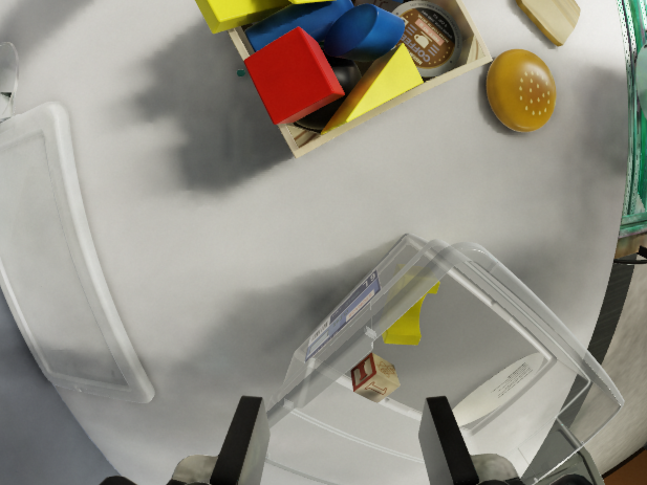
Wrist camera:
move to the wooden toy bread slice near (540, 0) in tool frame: Right: 17.3 cm, up: 22.9 cm, forward: 14.6 cm.
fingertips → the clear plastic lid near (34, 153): 32.9 cm.
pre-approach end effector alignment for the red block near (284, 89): Left: 2.8 cm, up: 11.7 cm.
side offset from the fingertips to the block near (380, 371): Right: 3.2 cm.
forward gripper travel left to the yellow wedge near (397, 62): 8.7 cm.
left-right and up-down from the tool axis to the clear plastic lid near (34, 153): Left: 28.9 cm, up: 10.1 cm.
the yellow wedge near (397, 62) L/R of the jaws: Right.
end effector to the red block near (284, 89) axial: 7.0 cm.
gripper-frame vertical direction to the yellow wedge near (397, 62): Up.
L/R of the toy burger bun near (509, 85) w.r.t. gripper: Right.
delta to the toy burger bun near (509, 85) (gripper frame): Right: 12.9 cm, up: 14.3 cm, forward: 14.3 cm.
